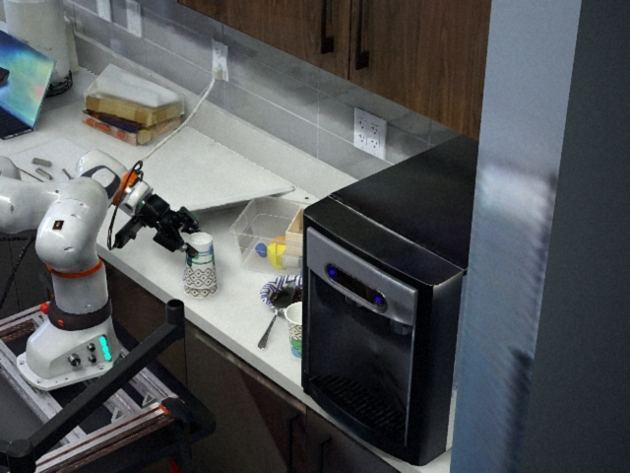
Give me the direct distance from the flat box at (101, 120) to the flat carton at (146, 102).
0.15 metres
distance from camera to the flat carton at (146, 102)?
3.54 metres
Estimate the distance from the camera to the flat box at (101, 120).
3.55 metres
Can you measure the surface at (80, 116) to the surface at (91, 54)?
0.35 metres
Between the surface at (425, 105) and the surface at (91, 54), which is at greater depth?
the surface at (91, 54)
Could you check which is nearer to the camera, the surface at (79, 375) or the surface at (135, 2)?
the surface at (79, 375)
